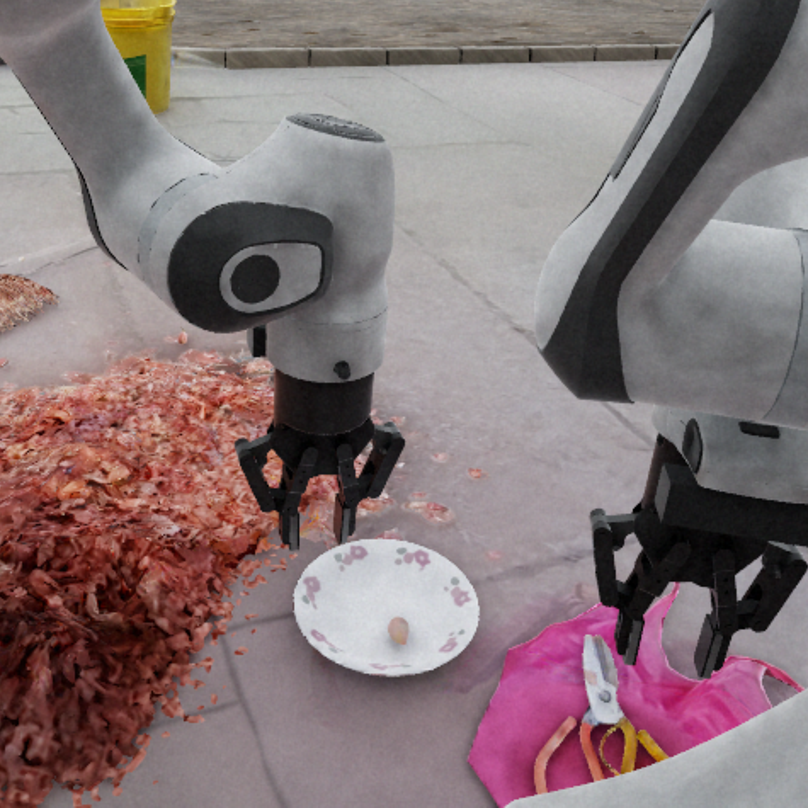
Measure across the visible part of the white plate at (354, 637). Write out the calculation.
Physical span ≈ 15.5 cm
Edge pixels: (293, 608), (477, 608)
Apparent span = 477 − 293 = 184 px
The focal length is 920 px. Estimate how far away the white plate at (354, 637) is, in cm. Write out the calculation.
Depth = focal length × physical span ÷ apparent span = 920 × 15.5 ÷ 184 = 77.5 cm
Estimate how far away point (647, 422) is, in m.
1.094
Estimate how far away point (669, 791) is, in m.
0.202
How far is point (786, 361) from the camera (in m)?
0.411
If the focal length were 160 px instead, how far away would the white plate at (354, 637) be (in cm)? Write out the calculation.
Depth = focal length × physical span ÷ apparent span = 160 × 15.5 ÷ 184 = 13.5 cm
